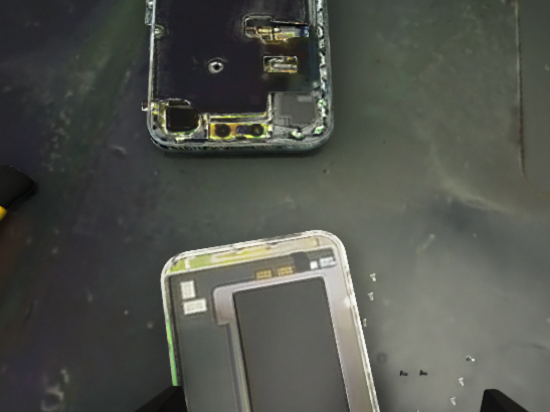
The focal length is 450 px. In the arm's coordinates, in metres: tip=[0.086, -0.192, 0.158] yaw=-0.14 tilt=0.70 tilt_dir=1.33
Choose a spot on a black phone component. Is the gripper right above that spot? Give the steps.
Black phone component: at (195, 36)
Where the gripper would land: (315, 390)
Offset right in the image ≈ -0.055 m
Offset up in the image ≈ 0.151 m
Image right, in the arm's axes = (cos(yaw), sin(yaw)) = (cos(-0.14), sin(-0.14)) = (0.990, -0.140)
Image up, in the arm's axes = (-sin(yaw), cos(yaw)) = (0.140, 0.990)
Move = offset right * image right + offset up * image up = -0.055 * (0.990, -0.140) + 0.151 * (0.140, 0.990) = (-0.033, 0.157) m
New position = tip + move = (0.086, -0.192) + (-0.033, 0.157) = (0.053, -0.035) m
Distance to move = sqrt((-0.033)^2 + 0.157^2) = 0.160 m
Lined up (within 0.02 m)? 0.160 >= 0.02, so no
